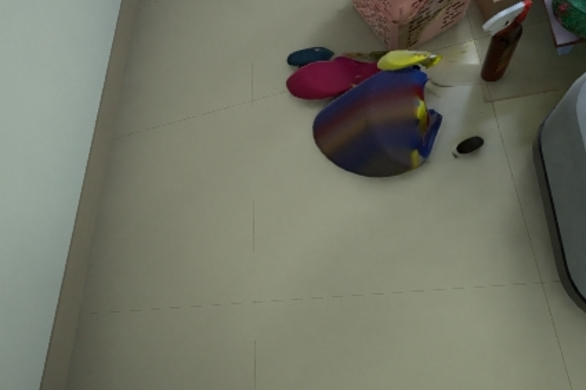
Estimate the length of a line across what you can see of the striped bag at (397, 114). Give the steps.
Real size: about 40.1 cm
Edge pixels: (318, 113), (442, 115)
Apparent size = sqrt((442 - 318)^2 + (115 - 113)^2) = 124 px
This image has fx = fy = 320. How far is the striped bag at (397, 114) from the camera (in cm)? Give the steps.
Depth = focal length * real size / apparent size = 320 * 40.1 / 124 = 103.5 cm
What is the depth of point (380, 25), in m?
1.117
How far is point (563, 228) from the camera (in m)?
0.744
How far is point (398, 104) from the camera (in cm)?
95.2
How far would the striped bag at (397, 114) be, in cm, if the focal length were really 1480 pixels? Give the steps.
Depth = focal length * real size / apparent size = 1480 * 40.1 / 124 = 478.6 cm
